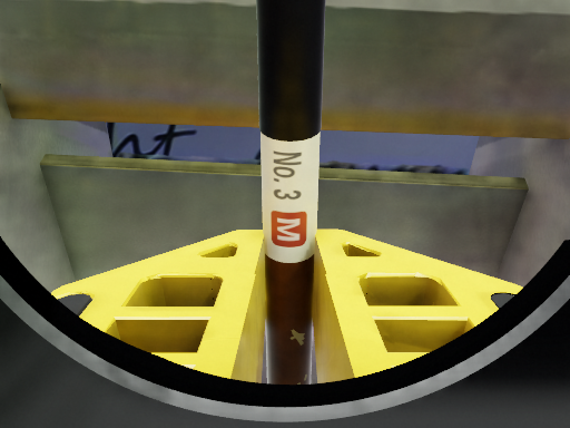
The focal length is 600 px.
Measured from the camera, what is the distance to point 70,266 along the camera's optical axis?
0.441m

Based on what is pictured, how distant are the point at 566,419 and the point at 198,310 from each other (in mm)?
57

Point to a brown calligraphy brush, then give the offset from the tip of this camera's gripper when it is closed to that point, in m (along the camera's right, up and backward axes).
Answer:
(286, 117), offset (-0.001, 0.020, 0.023)

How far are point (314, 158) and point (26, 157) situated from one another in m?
0.317

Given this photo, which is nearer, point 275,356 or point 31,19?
point 275,356

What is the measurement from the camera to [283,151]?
3.39 inches

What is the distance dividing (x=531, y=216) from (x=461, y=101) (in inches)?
3.90

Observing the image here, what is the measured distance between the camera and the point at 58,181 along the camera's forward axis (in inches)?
15.29

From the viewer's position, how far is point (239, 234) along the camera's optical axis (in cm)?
9.7

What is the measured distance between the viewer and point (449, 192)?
375mm

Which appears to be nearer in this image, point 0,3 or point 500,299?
point 500,299

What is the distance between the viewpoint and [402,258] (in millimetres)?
87

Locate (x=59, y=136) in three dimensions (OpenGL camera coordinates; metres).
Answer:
(-0.152, 0.052, -0.408)

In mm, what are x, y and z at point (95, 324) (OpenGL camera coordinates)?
(-21, -12, -68)

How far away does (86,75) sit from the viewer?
31.8cm

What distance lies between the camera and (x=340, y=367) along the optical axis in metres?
0.069

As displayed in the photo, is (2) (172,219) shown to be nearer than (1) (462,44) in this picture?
No
